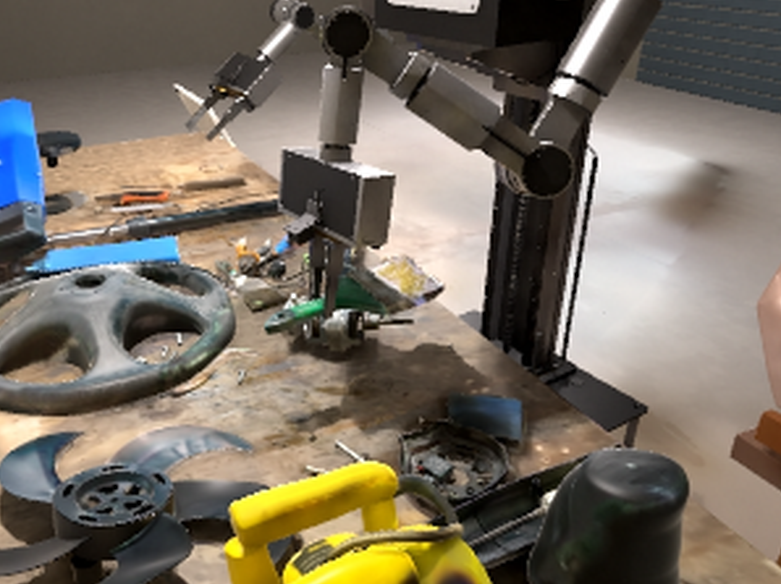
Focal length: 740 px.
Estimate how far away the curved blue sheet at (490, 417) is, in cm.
84.1
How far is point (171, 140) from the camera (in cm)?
204.9
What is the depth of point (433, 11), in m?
1.145
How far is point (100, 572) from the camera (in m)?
0.683
